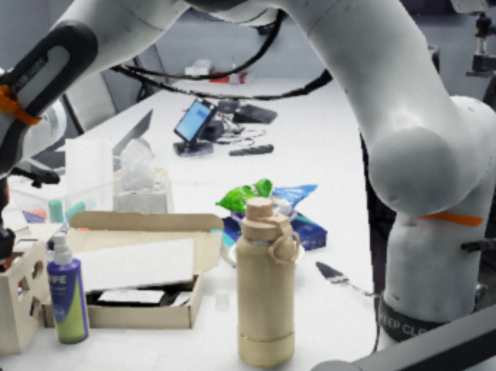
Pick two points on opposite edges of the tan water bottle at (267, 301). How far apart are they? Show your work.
Real span ~ 8.8 cm
Edge pixels: (237, 301), (294, 301)
Span in pixels = 294 - 237 = 57 px
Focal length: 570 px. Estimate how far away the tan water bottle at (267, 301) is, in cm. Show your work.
Distance from the camera = focal length * real span / span in pixels = 570 * 8.8 / 57 = 88.0 cm
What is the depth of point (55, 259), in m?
0.907
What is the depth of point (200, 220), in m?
1.179
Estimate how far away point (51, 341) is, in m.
0.955
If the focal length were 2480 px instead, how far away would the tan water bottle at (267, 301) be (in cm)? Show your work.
Distance from the camera = focal length * real span / span in pixels = 2480 * 8.8 / 57 = 382.9 cm
